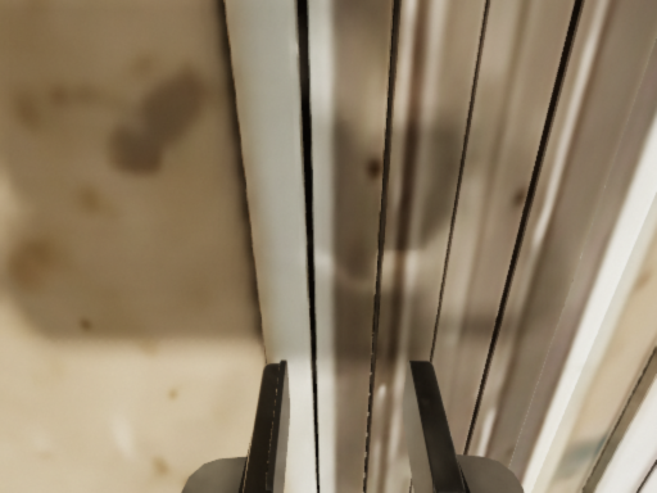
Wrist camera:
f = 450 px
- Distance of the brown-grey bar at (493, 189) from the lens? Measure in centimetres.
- 14.2 centimetres
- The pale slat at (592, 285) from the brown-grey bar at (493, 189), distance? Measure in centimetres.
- 5.9 centimetres
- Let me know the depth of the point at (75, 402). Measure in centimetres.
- 20.9 centimetres
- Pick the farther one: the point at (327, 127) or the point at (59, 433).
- the point at (59, 433)
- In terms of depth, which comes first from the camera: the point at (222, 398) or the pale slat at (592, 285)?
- the pale slat at (592, 285)
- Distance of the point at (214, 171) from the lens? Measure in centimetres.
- 14.9 centimetres
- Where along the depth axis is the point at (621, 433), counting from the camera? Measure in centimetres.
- 21.1 centimetres
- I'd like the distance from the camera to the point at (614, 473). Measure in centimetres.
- 22.5 centimetres
